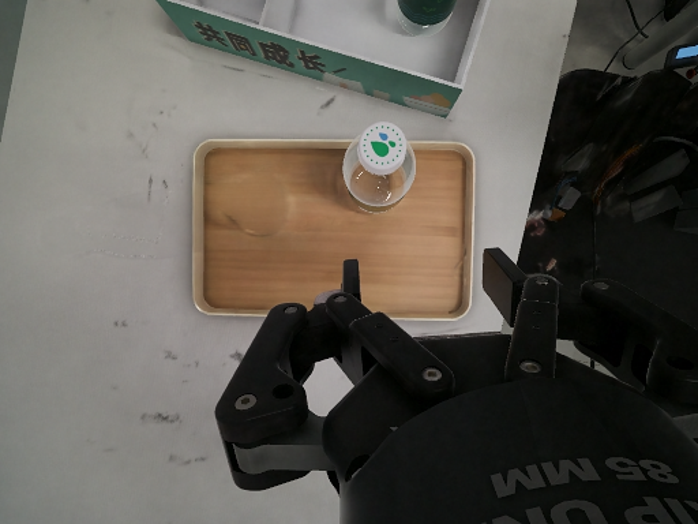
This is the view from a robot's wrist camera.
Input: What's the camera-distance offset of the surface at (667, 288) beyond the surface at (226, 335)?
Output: roughly 362 mm
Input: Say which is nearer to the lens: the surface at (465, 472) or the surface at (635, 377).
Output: the surface at (465, 472)
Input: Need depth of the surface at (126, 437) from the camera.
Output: roughly 478 mm
